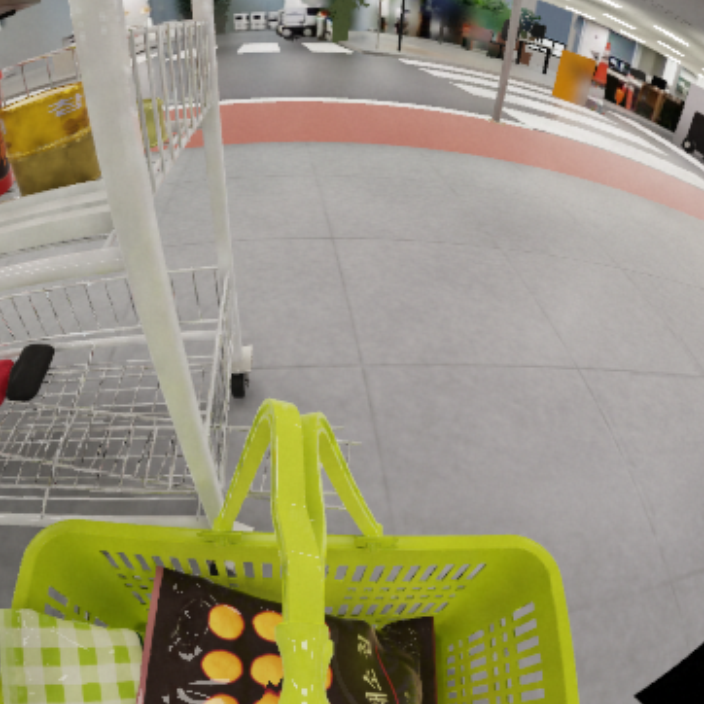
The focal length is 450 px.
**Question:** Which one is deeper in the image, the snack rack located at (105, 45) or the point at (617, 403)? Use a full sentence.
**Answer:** Of the point at (617, 403) and the snack rack located at (105, 45), the one farther from the camera is the point at (617, 403).

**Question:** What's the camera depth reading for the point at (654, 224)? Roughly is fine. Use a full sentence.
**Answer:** The point at (654, 224) sits 148 centimeters from the camera.

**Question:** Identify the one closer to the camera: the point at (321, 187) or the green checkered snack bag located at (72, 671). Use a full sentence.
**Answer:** Measured from the camera, the closer of the point at (321, 187) and the green checkered snack bag located at (72, 671) is the green checkered snack bag located at (72, 671).

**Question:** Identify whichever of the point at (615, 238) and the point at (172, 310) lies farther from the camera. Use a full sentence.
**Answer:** Comparing how far the point at (615, 238) and the point at (172, 310) are from the camera, the farther is the point at (615, 238).

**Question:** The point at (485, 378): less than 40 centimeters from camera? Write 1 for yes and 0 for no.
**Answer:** 0

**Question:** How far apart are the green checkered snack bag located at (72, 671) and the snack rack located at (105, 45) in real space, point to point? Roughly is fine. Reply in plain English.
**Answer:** Straight-line distance, the green checkered snack bag located at (72, 671) to the snack rack located at (105, 45): 29 centimeters.

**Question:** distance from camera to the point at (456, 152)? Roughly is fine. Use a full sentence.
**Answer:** Seen from the camera, the point at (456, 152) lies at a depth of 158 centimeters.

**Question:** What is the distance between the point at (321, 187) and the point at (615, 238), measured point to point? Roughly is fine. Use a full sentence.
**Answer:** The estimated distance from the point at (615, 238) to the point at (321, 187) is 91 centimeters.

